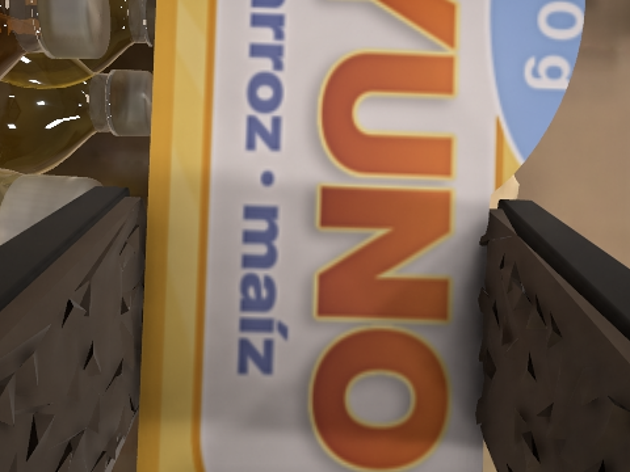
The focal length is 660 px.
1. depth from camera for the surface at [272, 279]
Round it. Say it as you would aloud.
eight centimetres
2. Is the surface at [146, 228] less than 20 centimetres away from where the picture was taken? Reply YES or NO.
YES
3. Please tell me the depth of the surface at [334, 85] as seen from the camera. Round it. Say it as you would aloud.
eight centimetres
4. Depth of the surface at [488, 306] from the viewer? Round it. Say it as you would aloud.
seven centimetres
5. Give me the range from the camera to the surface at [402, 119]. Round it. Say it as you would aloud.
eight centimetres
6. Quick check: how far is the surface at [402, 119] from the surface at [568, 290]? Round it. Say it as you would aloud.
three centimetres
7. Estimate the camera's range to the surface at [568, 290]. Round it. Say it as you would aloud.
five centimetres
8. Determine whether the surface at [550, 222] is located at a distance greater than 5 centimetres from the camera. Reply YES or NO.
YES
